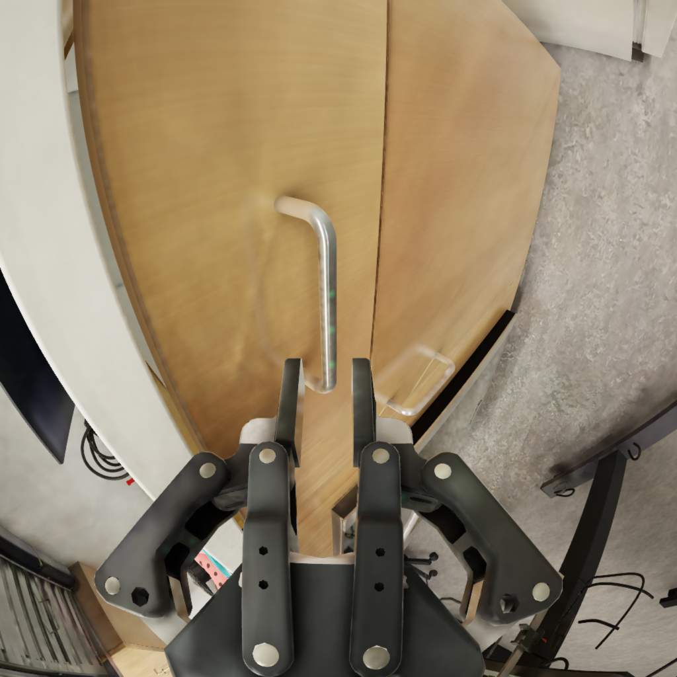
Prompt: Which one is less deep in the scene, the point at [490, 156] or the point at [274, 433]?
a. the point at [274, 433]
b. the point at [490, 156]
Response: a

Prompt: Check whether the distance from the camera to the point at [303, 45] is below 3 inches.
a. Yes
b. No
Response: b

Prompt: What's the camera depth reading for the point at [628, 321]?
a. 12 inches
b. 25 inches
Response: b

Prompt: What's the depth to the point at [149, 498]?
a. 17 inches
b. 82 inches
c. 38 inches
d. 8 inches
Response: c

